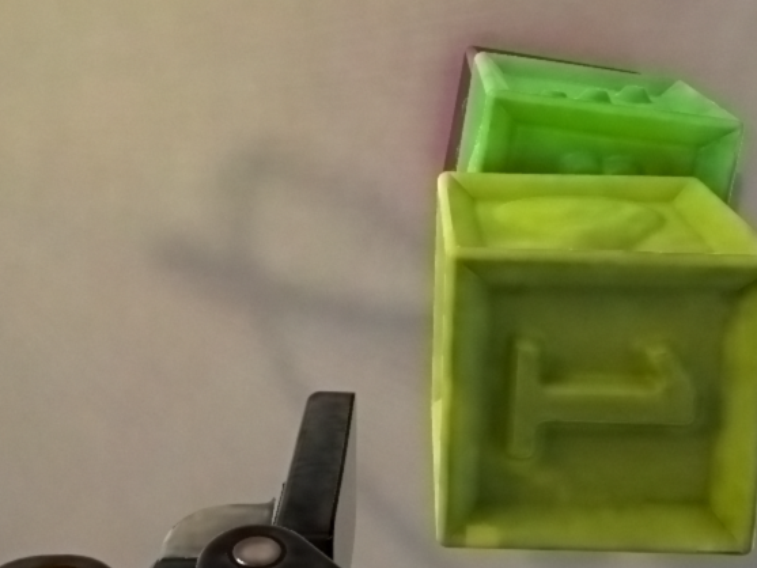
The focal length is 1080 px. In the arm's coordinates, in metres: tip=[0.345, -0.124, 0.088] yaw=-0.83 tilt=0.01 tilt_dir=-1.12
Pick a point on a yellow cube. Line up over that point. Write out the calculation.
Yellow cube: at (627, 320)
Where the gripper would land: (624, 388)
Gap right in the picture ≈ -0.001 m
Gap up in the picture ≈ 0.011 m
Picture right, in the arm's axes = (cos(yaw), sin(yaw)) = (cos(-0.83), sin(-0.83)) = (0.675, -0.738)
Picture up, in the arm's axes = (-sin(yaw), cos(yaw)) = (0.738, 0.675)
Move = gap right × picture right + gap up × picture up = -0.001 × (0.675, -0.738) + 0.011 × (0.738, 0.675) = (0.007, 0.008) m
Goal = tip + move = (0.345, -0.124) + (0.007, 0.008) = (0.352, -0.116) m
Length of the move = √(0.007² + 0.008²) = 0.011 m
Lined up before the move (within 0.02 m)? 0.011 < 0.02, so yes
